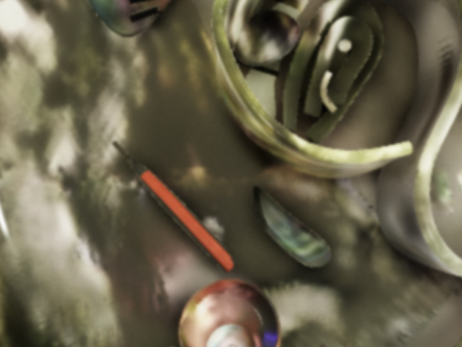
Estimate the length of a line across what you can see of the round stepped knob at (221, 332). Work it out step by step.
Real span ≈ 4.6 cm
Endpoints: (178, 332), (280, 332)
Span in pixels = 280 - 178 = 102 px
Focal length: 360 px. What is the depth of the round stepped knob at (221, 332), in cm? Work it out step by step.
Distance from the camera = focal length * real span / span in pixels = 360 * 4.6 / 102 = 16.2 cm
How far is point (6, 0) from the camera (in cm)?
17.1
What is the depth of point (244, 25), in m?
0.184
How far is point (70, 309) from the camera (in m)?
0.176
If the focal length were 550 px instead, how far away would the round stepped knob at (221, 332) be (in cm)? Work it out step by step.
Distance from the camera = focal length * real span / span in pixels = 550 * 4.6 / 102 = 24.8 cm
